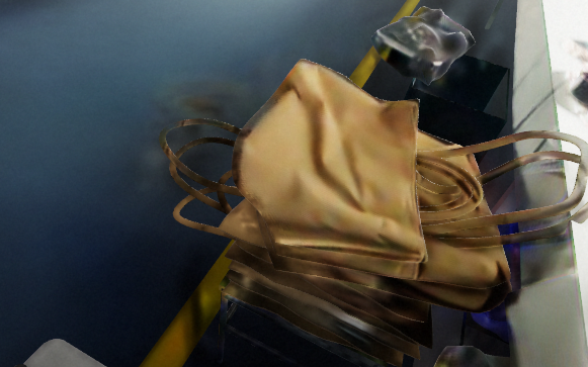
The distance between the camera and the bag located at (353, 177) comes out to 71.3 centimeters.
In this photo, of the surface at (416, 56) and the surface at (318, 231), the more distant one is the surface at (416, 56).
Measured from the camera, the surface at (582, 81) is 91.0 centimeters away.
From where the picture was taken, the surface at (407, 309) is about 66.1 centimeters away.
The surface at (288, 295) appears at a camera distance of 80.2 centimeters.
The estimated distance from the bag located at (353, 177) to the surface at (232, 233) is 24.5 centimeters.
Measured from the camera, the surface at (232, 233) is 73.3 centimeters away.
The surface at (288, 295) and the surface at (407, 309) are 24.4 centimeters apart.
